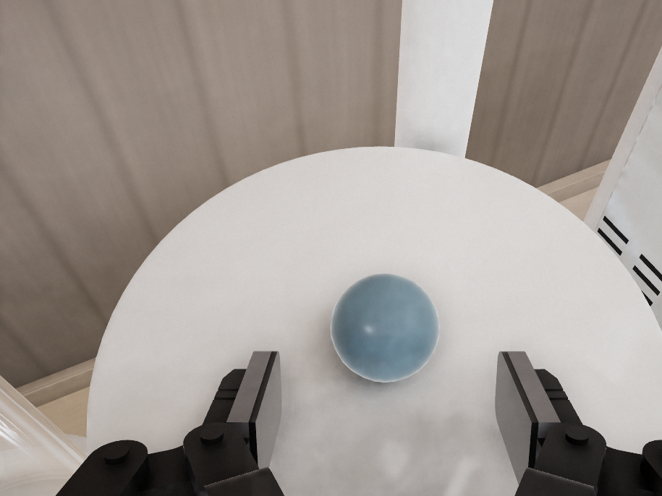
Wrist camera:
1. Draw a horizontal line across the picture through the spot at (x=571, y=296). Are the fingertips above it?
no
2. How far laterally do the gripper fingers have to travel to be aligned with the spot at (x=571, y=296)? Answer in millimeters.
right: 63 mm
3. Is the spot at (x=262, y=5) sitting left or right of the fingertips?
left
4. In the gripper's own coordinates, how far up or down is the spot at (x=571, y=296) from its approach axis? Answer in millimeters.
up: 9 mm
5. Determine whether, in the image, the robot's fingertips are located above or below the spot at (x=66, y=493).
above
